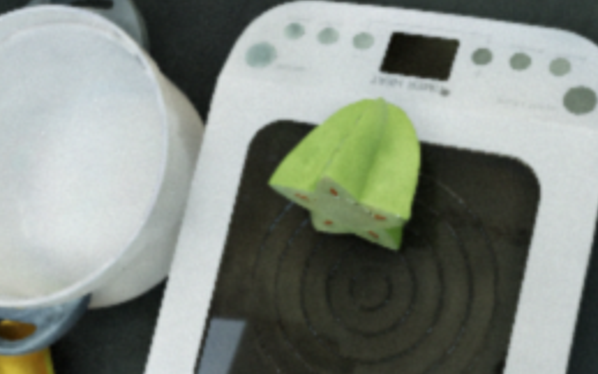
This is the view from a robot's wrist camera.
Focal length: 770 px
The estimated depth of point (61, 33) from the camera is thirty-three centimetres.
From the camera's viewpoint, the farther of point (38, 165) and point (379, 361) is point (38, 165).
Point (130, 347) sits thirty-four centimetres from the camera.
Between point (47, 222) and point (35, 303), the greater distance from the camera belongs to point (47, 222).
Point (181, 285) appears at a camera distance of thirty centimetres.
